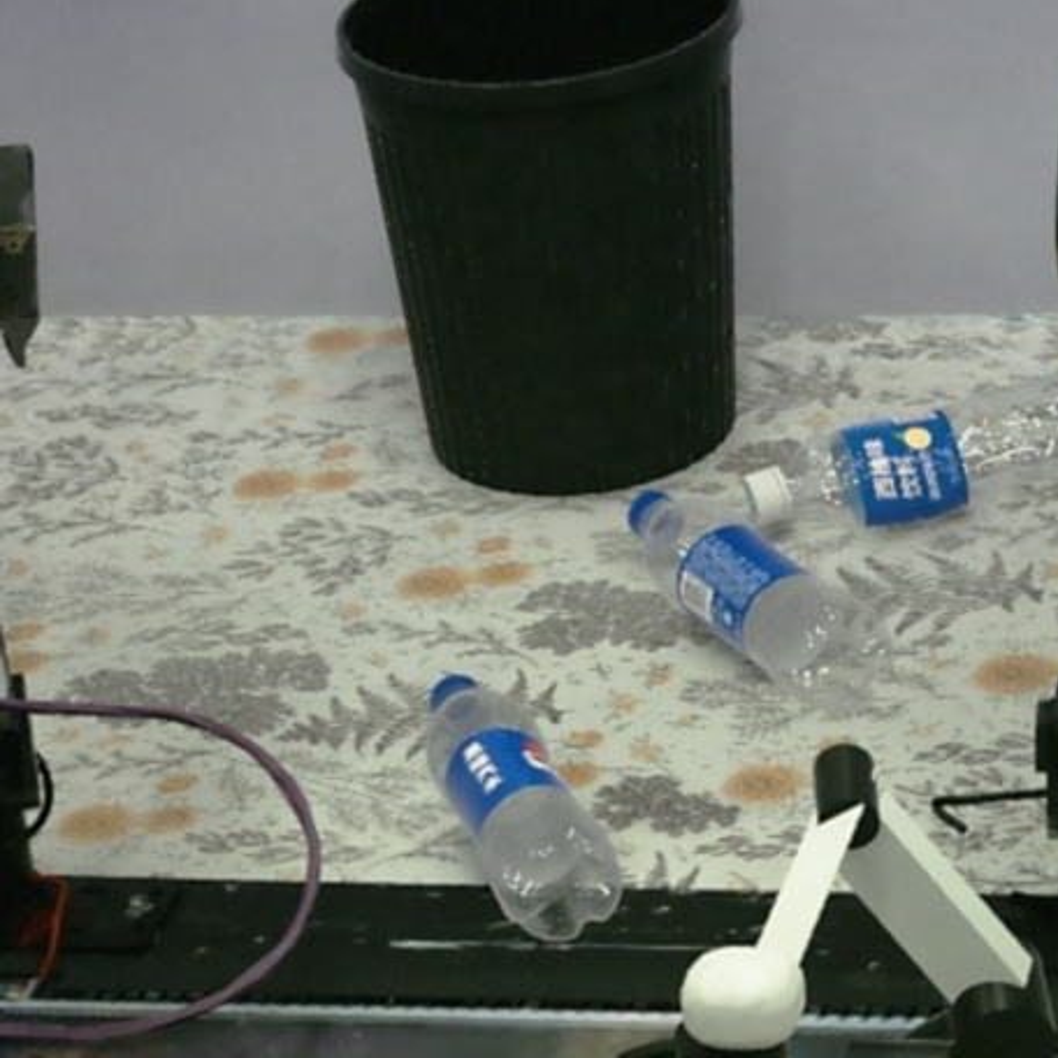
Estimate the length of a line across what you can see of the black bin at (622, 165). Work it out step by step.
True size ≈ 20.5 cm
Edges: (383, 220), (732, 220)
Apparent size = 732 - 383 = 349 px
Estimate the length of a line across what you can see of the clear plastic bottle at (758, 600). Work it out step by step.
True size ≈ 5.6 cm
Edges: (729, 642), (788, 559)
Apparent size = √((788 - 729)² + (642 - 559)²) = 102 px
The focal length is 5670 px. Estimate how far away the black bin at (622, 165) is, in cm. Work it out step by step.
Depth = focal length · true size / apparent size = 5670 · 20.5 / 349 = 333.1 cm
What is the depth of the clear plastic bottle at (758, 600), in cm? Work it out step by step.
Depth = focal length · true size / apparent size = 5670 · 5.6 / 102 = 311.3 cm
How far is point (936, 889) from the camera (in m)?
2.160
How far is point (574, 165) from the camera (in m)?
3.247
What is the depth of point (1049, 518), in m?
3.287
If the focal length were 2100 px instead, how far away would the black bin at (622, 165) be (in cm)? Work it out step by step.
Depth = focal length · true size / apparent size = 2100 · 20.5 / 349 = 123.4 cm
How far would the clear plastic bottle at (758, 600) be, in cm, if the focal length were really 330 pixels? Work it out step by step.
Depth = focal length · true size / apparent size = 330 · 5.6 / 102 = 18.1 cm
